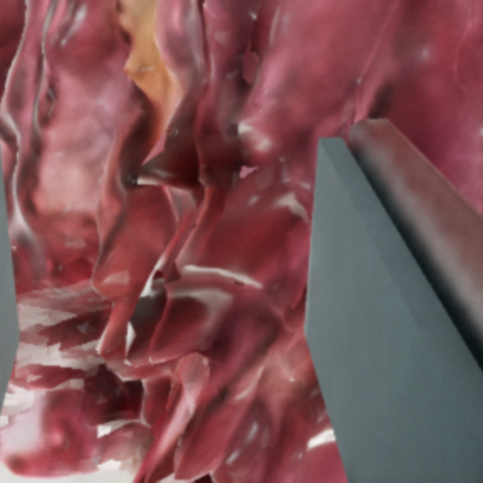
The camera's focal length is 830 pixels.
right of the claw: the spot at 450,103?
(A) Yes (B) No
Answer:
A
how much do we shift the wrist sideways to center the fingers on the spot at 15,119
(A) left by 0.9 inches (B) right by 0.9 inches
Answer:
A
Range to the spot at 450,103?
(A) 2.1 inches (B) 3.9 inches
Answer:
B
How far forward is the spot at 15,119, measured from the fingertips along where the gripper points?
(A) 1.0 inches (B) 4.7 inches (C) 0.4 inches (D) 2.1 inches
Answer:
D
